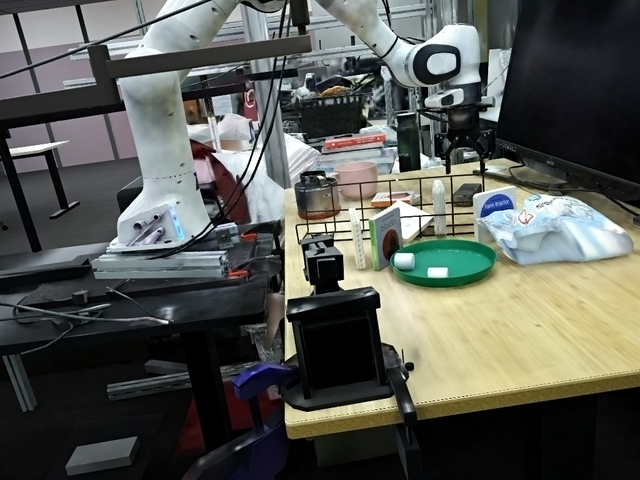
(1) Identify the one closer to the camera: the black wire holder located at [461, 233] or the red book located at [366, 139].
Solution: The black wire holder
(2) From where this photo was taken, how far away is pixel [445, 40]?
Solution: 113.4cm
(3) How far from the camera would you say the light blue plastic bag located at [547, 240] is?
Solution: 86.1cm
